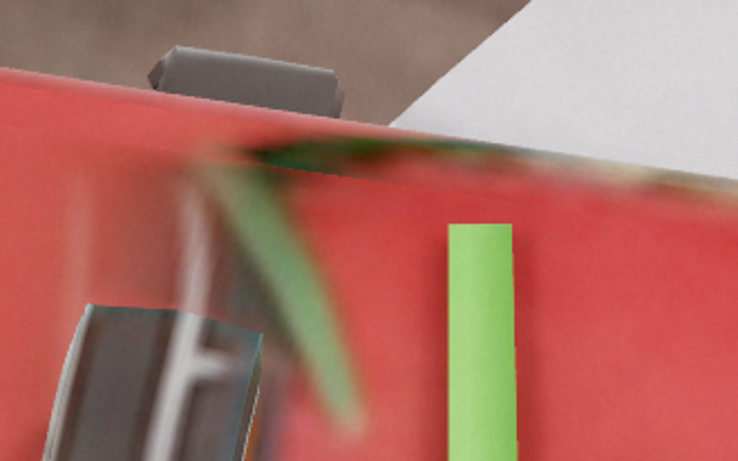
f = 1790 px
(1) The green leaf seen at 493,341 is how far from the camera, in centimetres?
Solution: roughly 17.9 centimeters
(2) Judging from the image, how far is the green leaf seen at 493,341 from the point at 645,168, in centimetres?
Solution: roughly 2.5 centimeters
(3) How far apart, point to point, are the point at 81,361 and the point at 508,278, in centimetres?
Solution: roughly 4.4 centimeters
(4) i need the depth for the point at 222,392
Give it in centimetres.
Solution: roughly 18.2 centimeters
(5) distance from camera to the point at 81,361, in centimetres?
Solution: roughly 18.2 centimeters
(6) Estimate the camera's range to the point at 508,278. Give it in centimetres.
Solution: roughly 17.8 centimeters
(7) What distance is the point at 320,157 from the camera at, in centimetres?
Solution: roughly 18.3 centimeters
